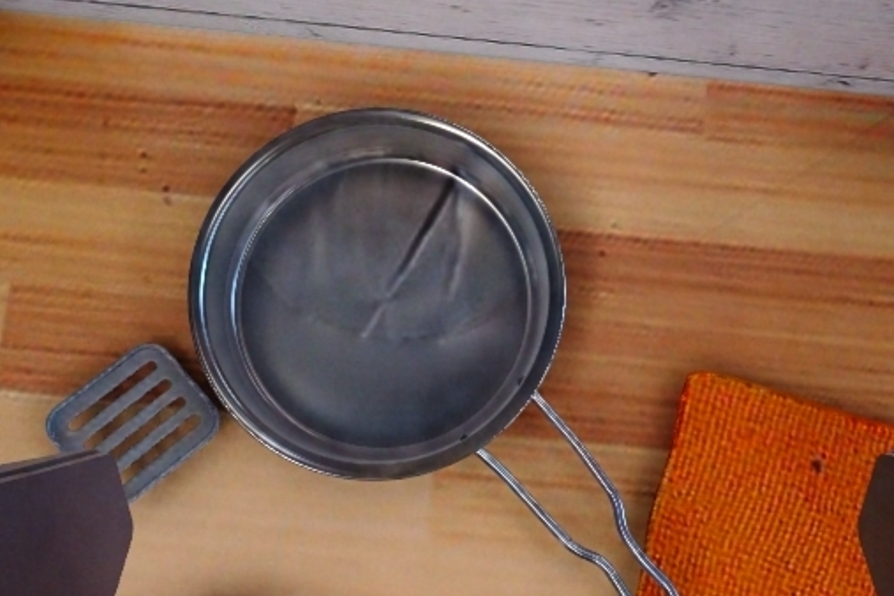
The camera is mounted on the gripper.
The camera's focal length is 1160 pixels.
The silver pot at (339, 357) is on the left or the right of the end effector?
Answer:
The answer is left.
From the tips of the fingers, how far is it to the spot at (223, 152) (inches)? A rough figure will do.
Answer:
approx 10 inches
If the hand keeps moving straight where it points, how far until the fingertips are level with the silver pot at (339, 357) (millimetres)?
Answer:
It's 168 millimetres.
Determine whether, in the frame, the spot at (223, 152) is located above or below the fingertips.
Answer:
The spot at (223, 152) appears above the fingertips in the frame.
